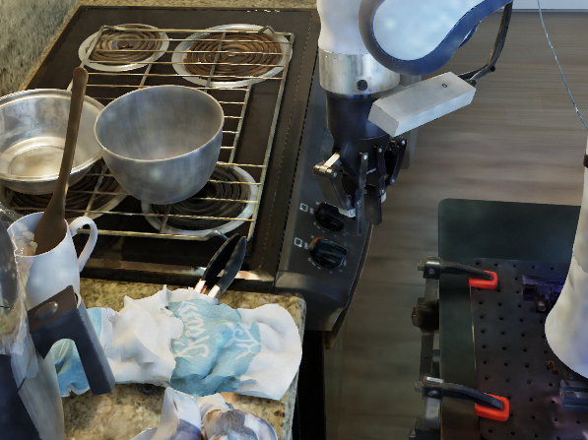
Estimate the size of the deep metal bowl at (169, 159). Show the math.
Physical size ≈ 19.2 cm
Edges: (105, 163), (223, 123)
Apparent size = √((223 − 105)² + (163 − 123)²) = 125 px
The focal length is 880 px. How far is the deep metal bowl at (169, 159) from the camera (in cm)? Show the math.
Depth = focal length × physical size / apparent size = 880 × 19.2 / 125 = 135.2 cm
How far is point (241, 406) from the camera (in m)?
1.08
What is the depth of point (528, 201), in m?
2.58
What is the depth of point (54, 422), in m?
0.97
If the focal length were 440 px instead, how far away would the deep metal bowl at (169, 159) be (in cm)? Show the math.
Depth = focal length × physical size / apparent size = 440 × 19.2 / 125 = 67.6 cm
